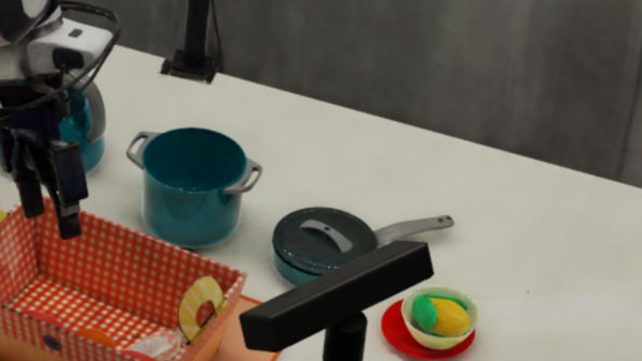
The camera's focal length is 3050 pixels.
Query: depth of point [140, 313]
1) 4.3 feet
2) 10.5 feet
3) 6.7 feet
Result: 2
Query: Give me the direct distance from the teal pot at [190, 194] to point [140, 313].
1) 0.5 feet
2) 1.7 feet
3) 0.9 feet
Result: 1
Query: What's the depth to the teal pot at [190, 194]?
1) 10.6 feet
2) 6.7 feet
Result: 1
Query: How far is point [317, 17] from where the picture was taken?
1) 11.8 feet
2) 8.2 feet
3) 5.7 feet
4) 16.8 feet
Result: 1
